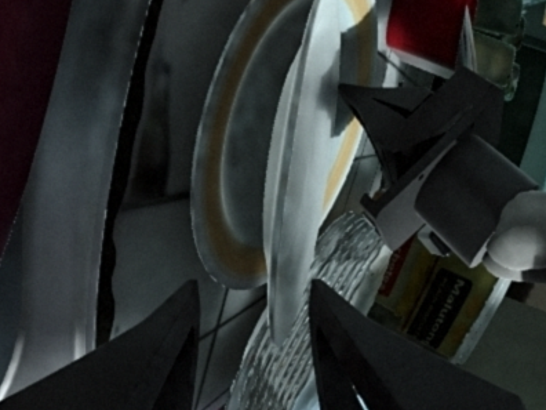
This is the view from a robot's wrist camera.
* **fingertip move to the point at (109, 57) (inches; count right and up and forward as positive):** [-1.7, 2.8, 0.8]
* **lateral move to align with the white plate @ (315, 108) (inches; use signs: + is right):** 1.5
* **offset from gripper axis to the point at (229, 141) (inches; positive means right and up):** [-0.4, 1.0]
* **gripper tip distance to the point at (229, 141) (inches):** 3.1
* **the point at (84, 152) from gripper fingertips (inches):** 2.7
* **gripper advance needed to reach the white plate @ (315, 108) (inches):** 5.3
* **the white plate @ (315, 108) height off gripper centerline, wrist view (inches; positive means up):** 1.0
